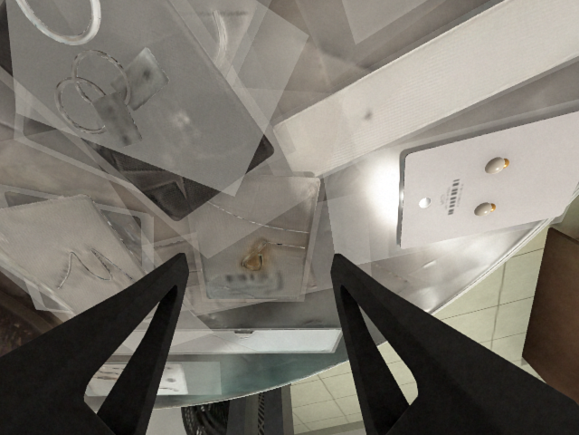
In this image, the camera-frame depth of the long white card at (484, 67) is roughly 3.2 inches.
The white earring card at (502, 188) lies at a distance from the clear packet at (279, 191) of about 4.3 inches.
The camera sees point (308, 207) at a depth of 4.1 inches.
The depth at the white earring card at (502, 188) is 4.5 inches.
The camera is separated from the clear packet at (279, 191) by 3.7 inches.
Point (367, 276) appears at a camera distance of 3.5 inches.
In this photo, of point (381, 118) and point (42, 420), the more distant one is point (381, 118).
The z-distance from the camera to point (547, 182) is 4.5 inches.
